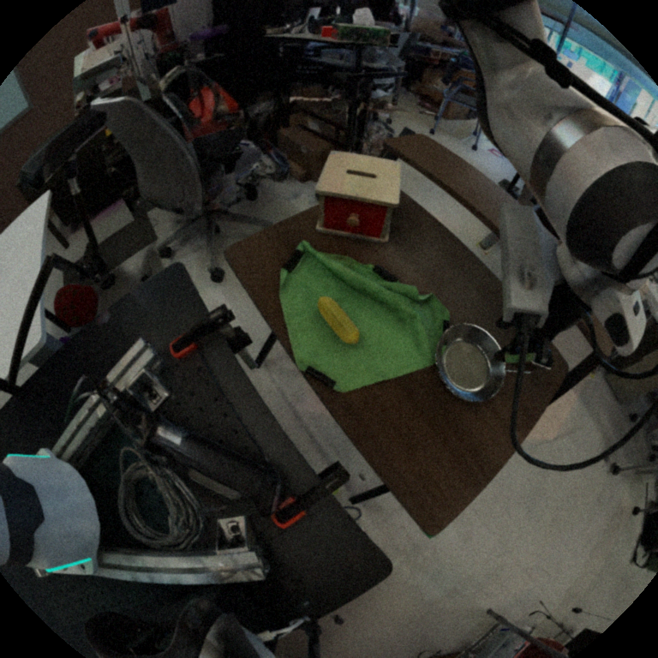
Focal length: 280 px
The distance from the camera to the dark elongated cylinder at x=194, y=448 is 28 cm.
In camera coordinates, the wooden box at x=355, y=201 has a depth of 47 cm.
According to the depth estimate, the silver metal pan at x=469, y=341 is 46 cm from the camera.
